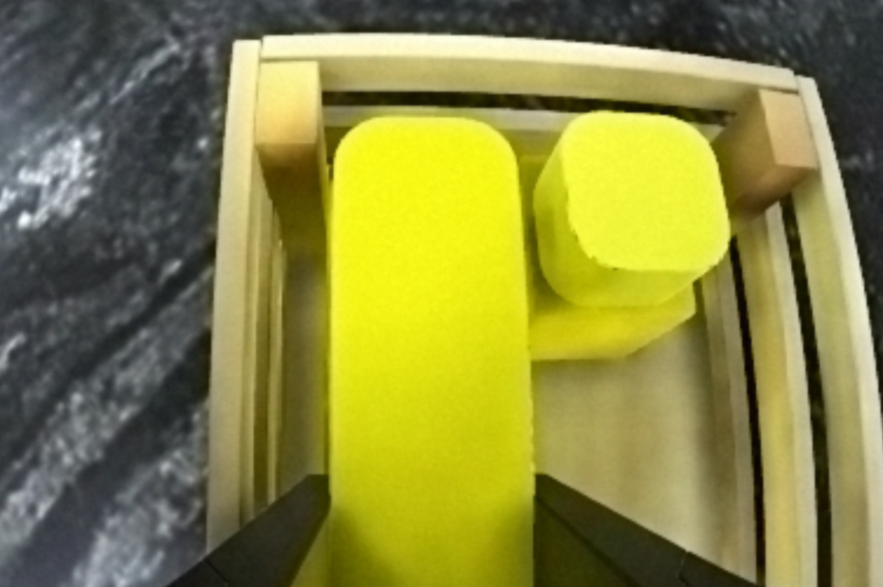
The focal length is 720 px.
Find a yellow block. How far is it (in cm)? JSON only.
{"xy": [423, 397], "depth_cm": 9.9}
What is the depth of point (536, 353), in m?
0.15
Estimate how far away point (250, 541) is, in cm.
7.8
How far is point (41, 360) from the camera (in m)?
0.16
